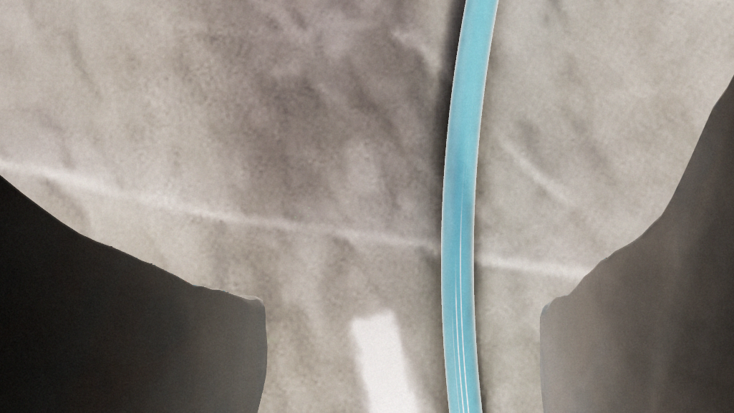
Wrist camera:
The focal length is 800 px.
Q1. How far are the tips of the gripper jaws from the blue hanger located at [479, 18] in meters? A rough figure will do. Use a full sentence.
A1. From the end effector fingertips to the blue hanger located at [479, 18] it is 0.05 m.

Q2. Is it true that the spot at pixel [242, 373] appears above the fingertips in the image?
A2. No.

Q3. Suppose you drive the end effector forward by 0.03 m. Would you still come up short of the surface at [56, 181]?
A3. yes

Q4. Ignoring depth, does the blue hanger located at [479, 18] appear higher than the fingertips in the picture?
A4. Yes.

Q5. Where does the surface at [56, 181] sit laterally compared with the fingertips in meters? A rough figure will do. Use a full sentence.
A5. The left-right offset of the surface at [56, 181] with respect to the end effector is 0.07 m to the left.

